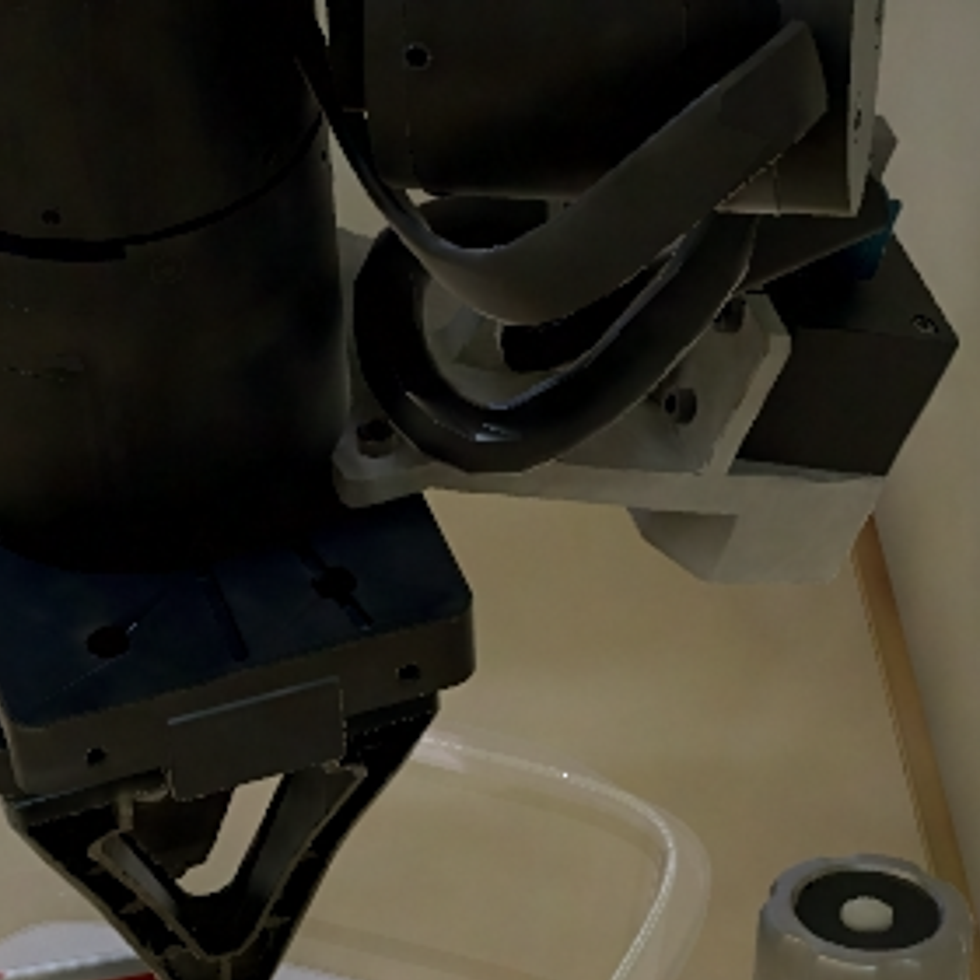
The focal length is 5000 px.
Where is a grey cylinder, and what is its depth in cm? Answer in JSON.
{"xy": [880, 960], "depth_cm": 60.5}
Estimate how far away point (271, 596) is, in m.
0.658
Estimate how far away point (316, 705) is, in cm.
65.6
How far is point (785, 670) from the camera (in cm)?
86.2
